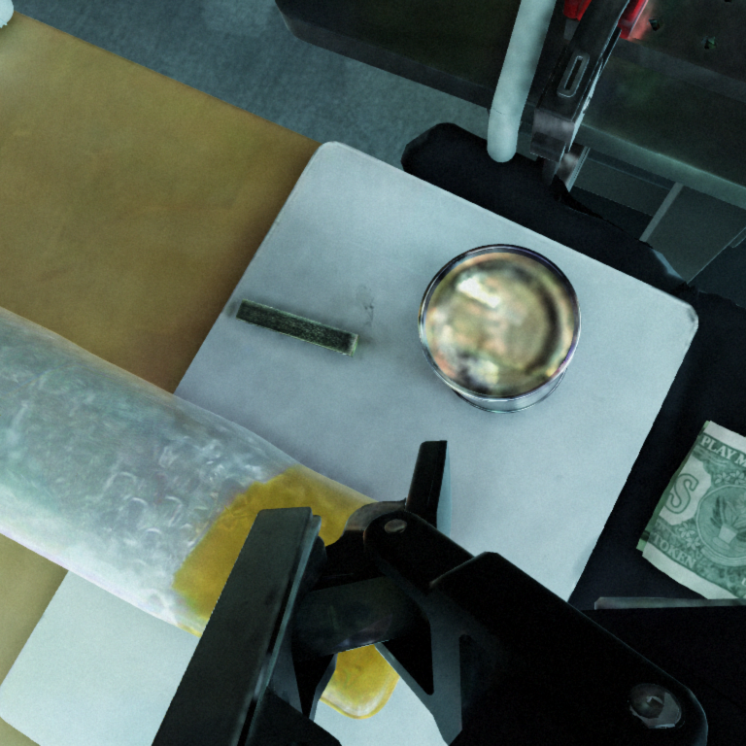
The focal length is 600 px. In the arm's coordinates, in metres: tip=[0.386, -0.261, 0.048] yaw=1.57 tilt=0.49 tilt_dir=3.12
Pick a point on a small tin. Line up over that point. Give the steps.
Small tin: pixel (500, 333)
Where the gripper would land: (563, 456)
Offset right in the image ≈ -0.027 m
Offset up in the image ≈ 0.044 m
Image right, in the arm's axes = (cos(yaw), sin(yaw)) = (cos(1.57), sin(1.57)) = (0.001, 1.000)
Image up, in the arm's axes = (-sin(yaw), cos(yaw)) = (-1.000, 0.001)
Move = offset right · image right + offset up · image up = -0.027 · (0.001, 1.000) + 0.044 · (-1.000, 0.001) = (-0.044, -0.027) m
Target = tip + move = (0.386, -0.261) + (-0.044, -0.027) = (0.342, -0.288) m
Length of the move = √((-0.044)² + (-0.027)²) = 0.052 m
Lined up to begin with (within 0.02 m)? 0.052 ≥ 0.02, so no
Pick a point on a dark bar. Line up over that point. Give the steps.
Dark bar: pixel (326, 332)
Where the gripper would land: (563, 456)
Offset right in the image ≈ -0.104 m
Offset up in the image ≈ 0.057 m
Image right, in the arm's axes = (cos(yaw), sin(yaw)) = (cos(1.57), sin(1.57)) = (0.001, 1.000)
Image up, in the arm's axes = (-sin(yaw), cos(yaw)) = (-1.000, 0.001)
Move = offset right · image right + offset up · image up = -0.104 · (0.001, 1.000) + 0.057 · (-1.000, 0.001) = (-0.057, -0.104) m
Target = tip + move = (0.386, -0.261) + (-0.057, -0.104) = (0.329, -0.365) m
Length of the move = √((-0.057)² + (-0.104)²) = 0.119 m
Lined up to begin with (within 0.02 m)? 0.119 ≥ 0.02, so no
